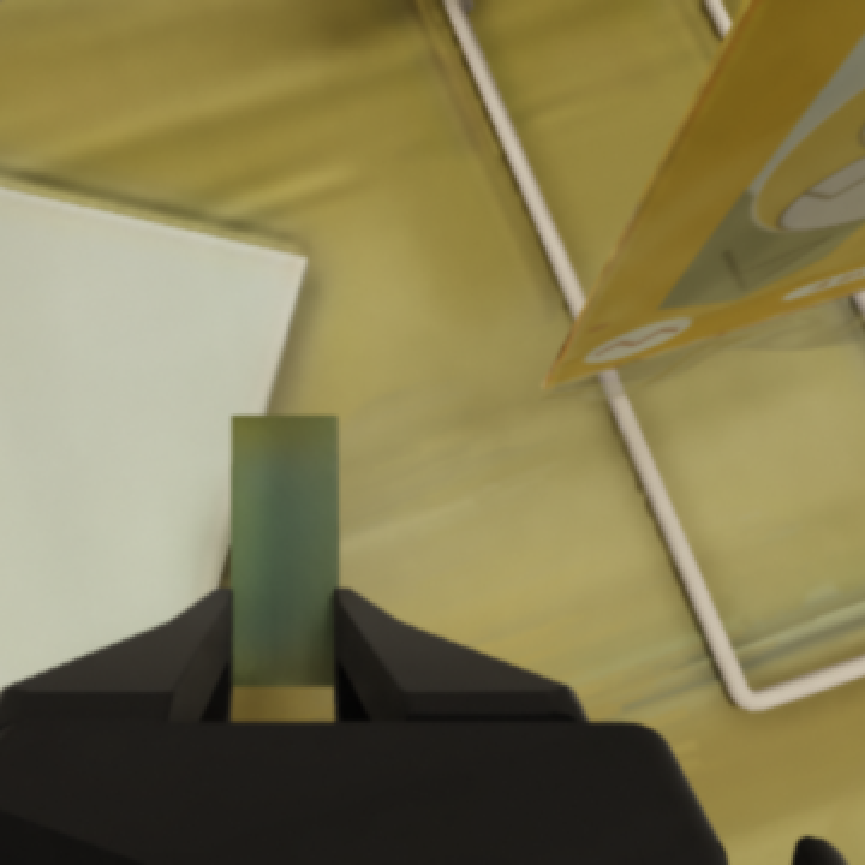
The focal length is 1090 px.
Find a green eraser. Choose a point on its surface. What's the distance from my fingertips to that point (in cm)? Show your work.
Where the fingertips would meet: pixel (282, 620), depth ≈ 19.1 cm
Green eraser: pixel (294, 558), depth ≈ 18.9 cm
Ahead = object depth - fingertip depth = 18.9 - 19.1 = -0.2 cm
Right of the fingertips ≈ 0.2 cm
Down from the fingertips ≈ -1.1 cm
Straight-line distance = √(ahead² + right² + down²) = √((-0.2)² + 0.2² + (-1.1)²) = 1.1 cm
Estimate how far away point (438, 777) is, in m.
0.10
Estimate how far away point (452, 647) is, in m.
0.14
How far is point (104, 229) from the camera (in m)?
0.29
